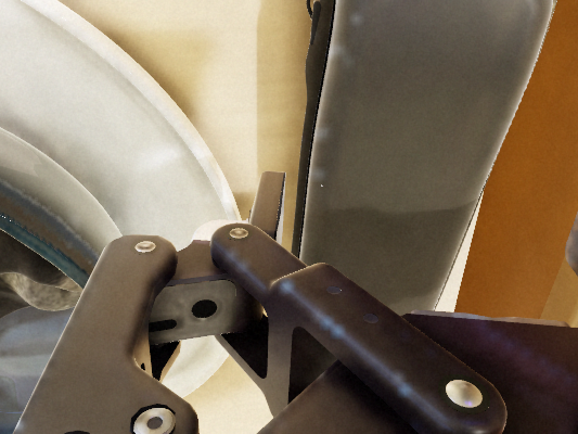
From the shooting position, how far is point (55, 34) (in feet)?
0.597

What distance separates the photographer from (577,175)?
0.310 m

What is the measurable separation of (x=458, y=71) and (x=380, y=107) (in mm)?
23

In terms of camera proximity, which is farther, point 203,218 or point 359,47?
point 203,218

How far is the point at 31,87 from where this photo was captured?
0.637 feet

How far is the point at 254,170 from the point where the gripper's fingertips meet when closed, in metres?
0.074

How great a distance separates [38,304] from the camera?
21.1cm

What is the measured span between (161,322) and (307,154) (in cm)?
8.9

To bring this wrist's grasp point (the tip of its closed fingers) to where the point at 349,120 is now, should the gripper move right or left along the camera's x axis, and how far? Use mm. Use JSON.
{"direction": "left", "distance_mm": 25}

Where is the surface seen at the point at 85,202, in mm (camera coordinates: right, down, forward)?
(-70, -5, 185)

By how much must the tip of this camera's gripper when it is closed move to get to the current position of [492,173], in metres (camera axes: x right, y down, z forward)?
(0.143, -0.032, 0.306)

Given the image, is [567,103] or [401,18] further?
[567,103]

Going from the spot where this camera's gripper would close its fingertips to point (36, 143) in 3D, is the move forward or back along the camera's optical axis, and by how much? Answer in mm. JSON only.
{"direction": "forward", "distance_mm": 41}

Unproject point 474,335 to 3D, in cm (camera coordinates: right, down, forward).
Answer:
(3.2, 2.1, 9.1)

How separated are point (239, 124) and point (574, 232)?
12.0 centimetres

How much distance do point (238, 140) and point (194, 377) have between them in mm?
140

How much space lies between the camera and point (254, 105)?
0.643 ft

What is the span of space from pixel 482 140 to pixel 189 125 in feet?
0.329

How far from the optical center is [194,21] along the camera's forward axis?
179mm

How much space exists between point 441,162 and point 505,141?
1.045 ft

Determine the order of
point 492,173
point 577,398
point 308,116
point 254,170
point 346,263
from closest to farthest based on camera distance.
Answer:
point 577,398 → point 308,116 → point 346,263 → point 254,170 → point 492,173

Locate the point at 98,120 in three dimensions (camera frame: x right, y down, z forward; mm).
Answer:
(-71, -36, 201)

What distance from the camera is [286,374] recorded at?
9.7 cm

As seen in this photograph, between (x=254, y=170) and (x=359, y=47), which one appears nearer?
(x=359, y=47)

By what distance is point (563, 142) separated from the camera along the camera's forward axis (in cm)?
33.1

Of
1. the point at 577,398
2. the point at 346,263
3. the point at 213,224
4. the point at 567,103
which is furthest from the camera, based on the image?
the point at 567,103

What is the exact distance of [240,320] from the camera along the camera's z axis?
11.6 centimetres
